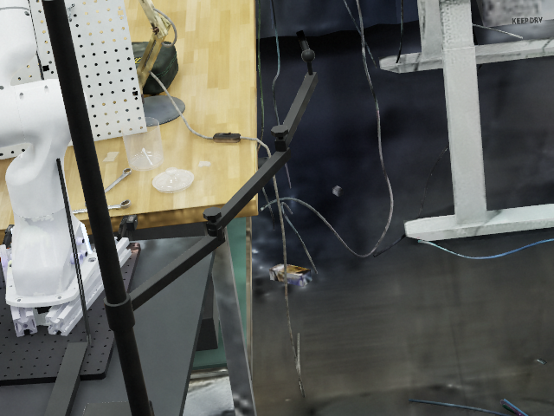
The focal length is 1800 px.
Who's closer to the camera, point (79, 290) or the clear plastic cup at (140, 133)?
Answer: Point (79, 290)
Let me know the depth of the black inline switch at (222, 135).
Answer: Around 4.11 m
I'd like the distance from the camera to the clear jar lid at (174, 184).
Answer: Around 3.94 m
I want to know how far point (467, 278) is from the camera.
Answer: Around 4.86 m
